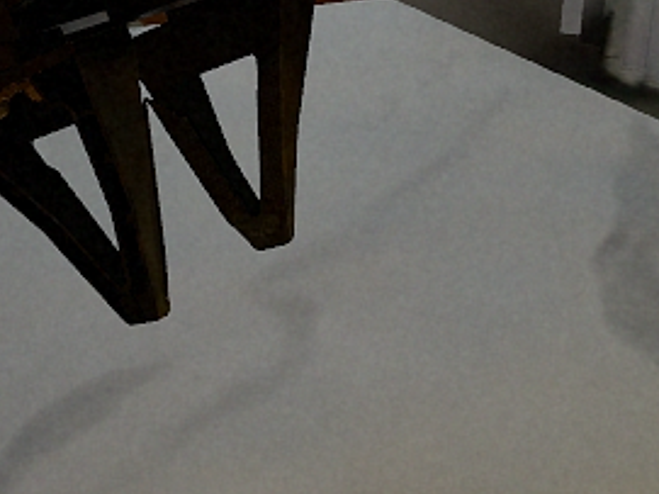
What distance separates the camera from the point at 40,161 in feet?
1.106

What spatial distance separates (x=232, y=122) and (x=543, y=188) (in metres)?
0.265

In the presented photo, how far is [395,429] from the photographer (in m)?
0.631

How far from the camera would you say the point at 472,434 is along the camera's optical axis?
0.630m

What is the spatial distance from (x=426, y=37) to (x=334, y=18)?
0.381 ft

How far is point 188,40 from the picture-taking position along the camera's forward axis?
377 millimetres

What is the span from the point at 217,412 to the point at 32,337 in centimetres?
13.2

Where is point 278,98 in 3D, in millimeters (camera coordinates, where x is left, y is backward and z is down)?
(15, -363, -43)

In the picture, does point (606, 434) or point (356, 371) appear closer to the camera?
point (606, 434)

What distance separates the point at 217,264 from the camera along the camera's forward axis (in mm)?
792

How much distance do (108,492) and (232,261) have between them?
9.75 inches

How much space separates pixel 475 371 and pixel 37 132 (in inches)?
15.60

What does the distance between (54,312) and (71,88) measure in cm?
43.8

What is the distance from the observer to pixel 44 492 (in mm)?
573

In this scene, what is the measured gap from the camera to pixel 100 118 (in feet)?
0.980

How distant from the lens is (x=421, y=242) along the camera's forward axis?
0.828 metres

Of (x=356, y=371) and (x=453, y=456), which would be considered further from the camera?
(x=356, y=371)

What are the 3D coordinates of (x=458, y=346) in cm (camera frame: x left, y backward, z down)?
(-7.0, -70.7, 5.5)

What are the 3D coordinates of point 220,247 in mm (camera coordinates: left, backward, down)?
(71, -815, 0)

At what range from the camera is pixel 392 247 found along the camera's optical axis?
32.31 inches
